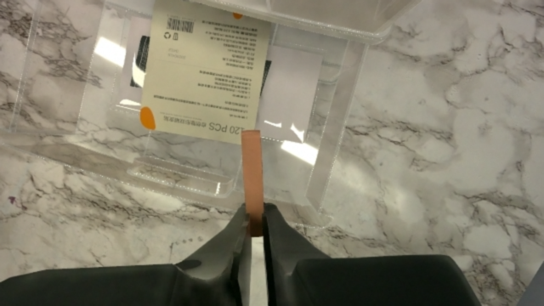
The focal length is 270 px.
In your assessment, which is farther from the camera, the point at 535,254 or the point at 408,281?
the point at 535,254

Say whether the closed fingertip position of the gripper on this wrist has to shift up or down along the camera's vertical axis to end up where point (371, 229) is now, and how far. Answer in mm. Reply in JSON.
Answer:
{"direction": "down", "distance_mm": 64}

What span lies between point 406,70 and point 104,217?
1.276 feet

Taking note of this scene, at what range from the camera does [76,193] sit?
1.030ft

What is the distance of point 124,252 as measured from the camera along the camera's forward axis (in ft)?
1.04

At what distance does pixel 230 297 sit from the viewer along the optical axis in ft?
0.24

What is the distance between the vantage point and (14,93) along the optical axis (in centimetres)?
30.7

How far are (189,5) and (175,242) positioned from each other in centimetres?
25.2

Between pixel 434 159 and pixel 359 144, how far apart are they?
89mm

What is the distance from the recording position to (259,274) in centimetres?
31.9

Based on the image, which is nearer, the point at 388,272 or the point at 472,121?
the point at 388,272

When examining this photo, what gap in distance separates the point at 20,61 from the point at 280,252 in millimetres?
390

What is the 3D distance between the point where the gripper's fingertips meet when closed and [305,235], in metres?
0.20

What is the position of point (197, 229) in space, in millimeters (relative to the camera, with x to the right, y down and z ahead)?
(-88, 90, 316)

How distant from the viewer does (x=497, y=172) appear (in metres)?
0.31

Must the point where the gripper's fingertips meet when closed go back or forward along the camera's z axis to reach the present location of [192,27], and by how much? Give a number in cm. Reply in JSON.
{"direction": "forward", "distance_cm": 8.3}

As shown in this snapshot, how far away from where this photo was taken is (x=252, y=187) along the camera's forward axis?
12.1 cm

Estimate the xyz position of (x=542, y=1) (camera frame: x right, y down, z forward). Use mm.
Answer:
(302, -169, 298)

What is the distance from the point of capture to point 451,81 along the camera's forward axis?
30.4 centimetres

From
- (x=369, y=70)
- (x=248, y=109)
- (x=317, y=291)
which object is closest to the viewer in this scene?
(x=317, y=291)

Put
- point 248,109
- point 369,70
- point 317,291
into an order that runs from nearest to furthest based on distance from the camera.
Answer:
1. point 317,291
2. point 248,109
3. point 369,70

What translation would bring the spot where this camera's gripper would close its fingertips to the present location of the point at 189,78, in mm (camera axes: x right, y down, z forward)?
(-61, -89, 85)

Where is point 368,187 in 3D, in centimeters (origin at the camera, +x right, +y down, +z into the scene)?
(11.3, 4.0, 31.2)

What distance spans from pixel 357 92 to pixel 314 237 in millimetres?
176

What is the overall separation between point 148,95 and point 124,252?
8.02 inches

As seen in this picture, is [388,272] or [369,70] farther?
[369,70]

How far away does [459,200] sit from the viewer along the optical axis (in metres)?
0.31
